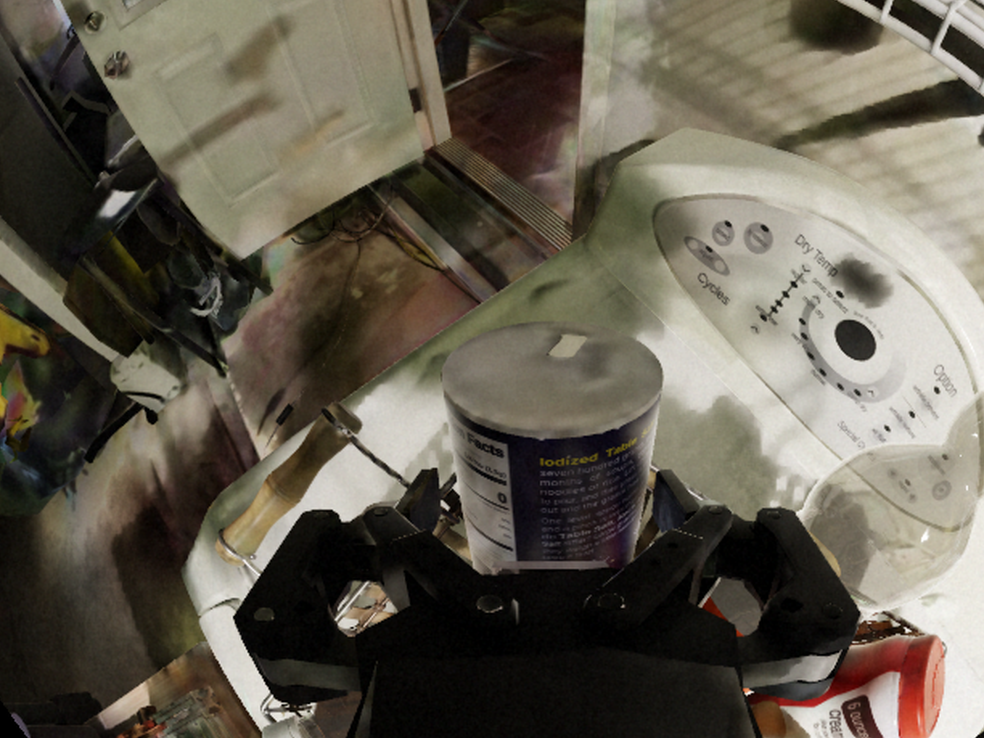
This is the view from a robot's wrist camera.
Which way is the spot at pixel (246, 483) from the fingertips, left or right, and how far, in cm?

25 left

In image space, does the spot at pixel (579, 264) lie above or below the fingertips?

Above.

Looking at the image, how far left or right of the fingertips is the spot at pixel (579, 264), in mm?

30 right

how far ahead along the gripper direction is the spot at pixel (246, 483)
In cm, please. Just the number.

11

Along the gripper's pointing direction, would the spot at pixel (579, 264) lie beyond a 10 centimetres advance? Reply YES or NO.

YES.

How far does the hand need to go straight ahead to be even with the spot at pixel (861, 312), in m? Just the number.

0.07

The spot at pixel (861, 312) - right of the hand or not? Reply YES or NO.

YES.

